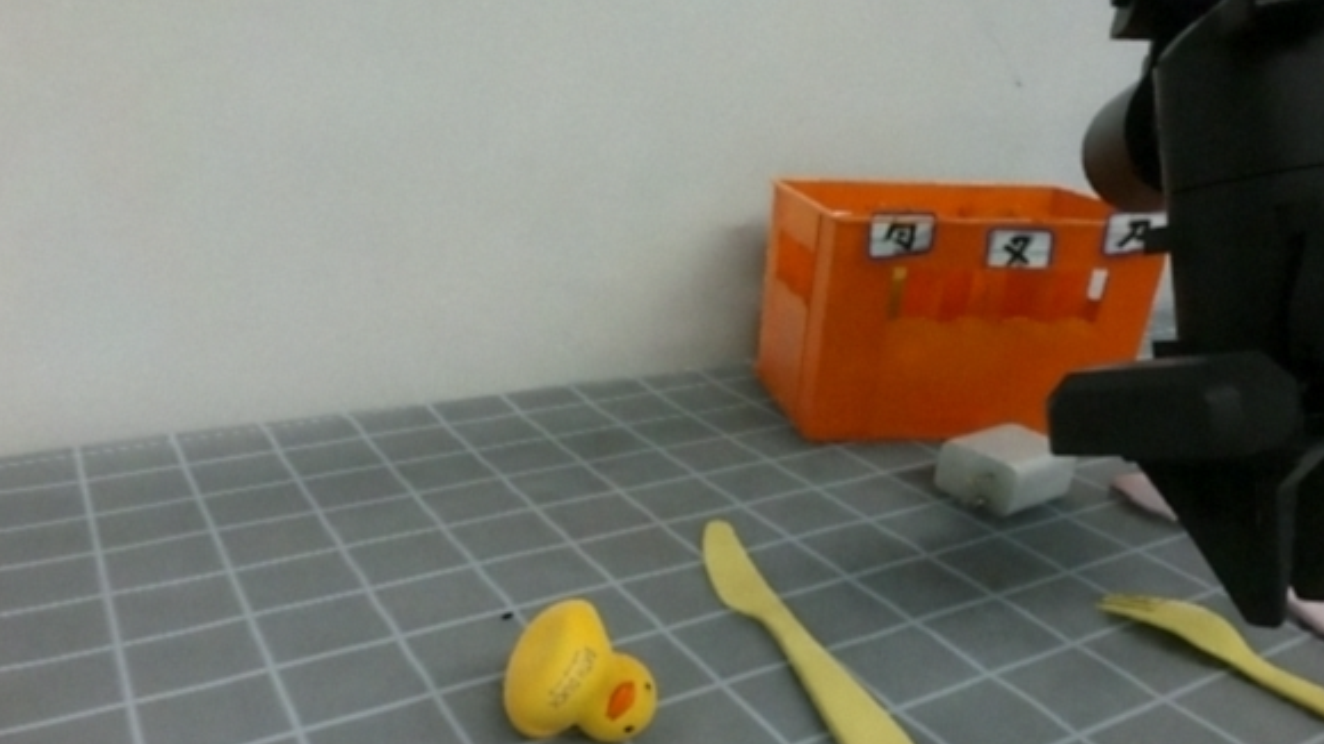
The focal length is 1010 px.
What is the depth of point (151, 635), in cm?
38.2
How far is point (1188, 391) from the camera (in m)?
0.297
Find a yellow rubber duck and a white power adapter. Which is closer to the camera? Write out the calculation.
Yellow rubber duck: at (606, 706), depth: about 32.0 cm
White power adapter: at (985, 480), depth: about 49.4 cm
Compare the depths: 32.0 < 49.4
Closer to the camera: yellow rubber duck
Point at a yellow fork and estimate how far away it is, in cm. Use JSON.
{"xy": [1211, 633], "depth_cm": 39.1}
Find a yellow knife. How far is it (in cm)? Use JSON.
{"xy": [843, 701], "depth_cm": 35.0}
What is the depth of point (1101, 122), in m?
0.433
